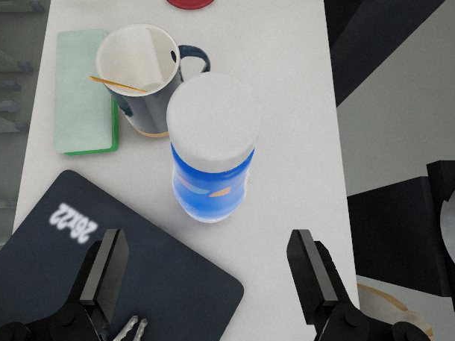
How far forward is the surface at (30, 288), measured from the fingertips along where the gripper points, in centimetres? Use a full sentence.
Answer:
Moving straight along its axis, the tool tip reaches the level of the surface at (30, 288) after 5.5 cm.
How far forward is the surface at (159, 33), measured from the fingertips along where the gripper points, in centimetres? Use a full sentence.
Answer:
Moving straight along its axis, the tool tip reaches the level of the surface at (159, 33) after 19.0 cm.
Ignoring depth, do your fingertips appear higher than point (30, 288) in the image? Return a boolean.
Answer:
True.
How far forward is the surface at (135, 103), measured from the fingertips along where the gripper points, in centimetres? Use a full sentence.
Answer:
Moving straight along its axis, the tool tip reaches the level of the surface at (135, 103) after 14.0 cm.
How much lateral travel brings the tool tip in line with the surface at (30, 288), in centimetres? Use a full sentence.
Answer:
The arm's lateral step to align the jaws with the surface at (30, 288) is 19.6 cm to the left.
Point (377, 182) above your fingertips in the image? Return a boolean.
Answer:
True.
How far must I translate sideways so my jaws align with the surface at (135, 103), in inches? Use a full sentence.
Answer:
The arm's lateral step to align the jaws with the surface at (135, 103) is 2.6 in to the left.
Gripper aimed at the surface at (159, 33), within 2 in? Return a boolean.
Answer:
False
